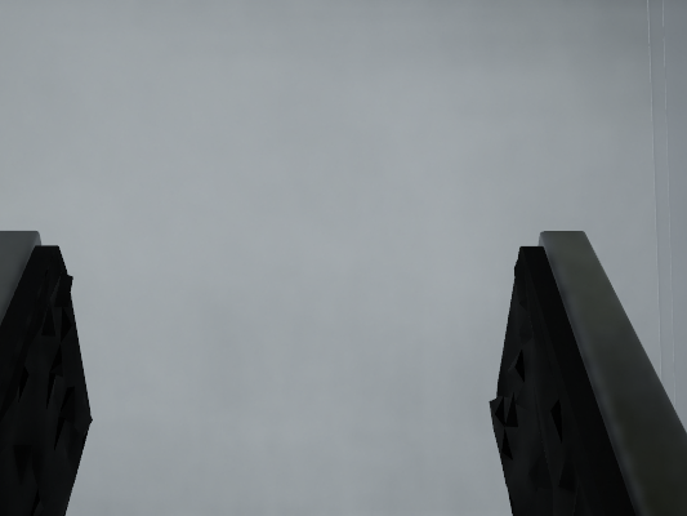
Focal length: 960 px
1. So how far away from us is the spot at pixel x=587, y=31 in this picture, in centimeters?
17.7 centimeters
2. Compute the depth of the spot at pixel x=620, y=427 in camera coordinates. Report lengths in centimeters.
6.7 centimeters
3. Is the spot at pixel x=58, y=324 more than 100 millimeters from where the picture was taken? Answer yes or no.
no
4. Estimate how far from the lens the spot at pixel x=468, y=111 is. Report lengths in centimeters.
18.0 centimeters
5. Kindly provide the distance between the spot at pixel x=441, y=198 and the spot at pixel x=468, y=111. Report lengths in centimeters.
1.7 centimeters
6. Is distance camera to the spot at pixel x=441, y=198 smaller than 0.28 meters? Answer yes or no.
yes
